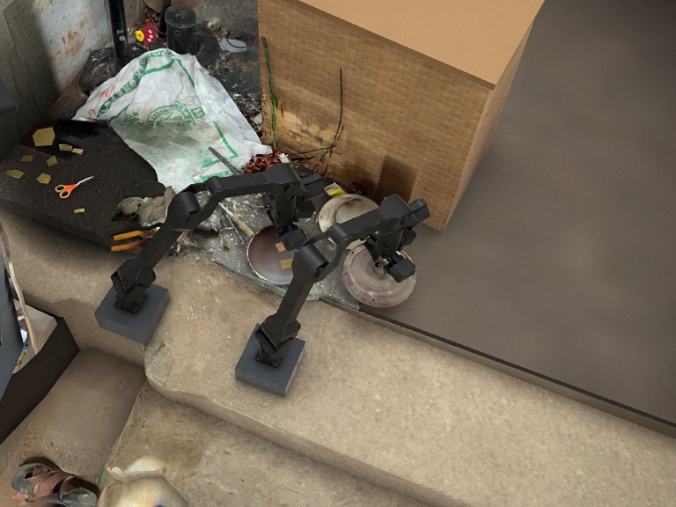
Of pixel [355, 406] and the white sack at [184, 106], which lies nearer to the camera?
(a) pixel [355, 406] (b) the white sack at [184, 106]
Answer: a
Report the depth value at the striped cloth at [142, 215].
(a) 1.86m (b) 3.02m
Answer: a
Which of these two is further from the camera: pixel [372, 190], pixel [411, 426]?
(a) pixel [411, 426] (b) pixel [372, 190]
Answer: b
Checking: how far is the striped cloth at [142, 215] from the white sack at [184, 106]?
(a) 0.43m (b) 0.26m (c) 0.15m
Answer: a
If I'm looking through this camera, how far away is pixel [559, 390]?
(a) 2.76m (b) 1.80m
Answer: b
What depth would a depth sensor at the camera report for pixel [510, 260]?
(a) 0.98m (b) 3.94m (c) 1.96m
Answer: c
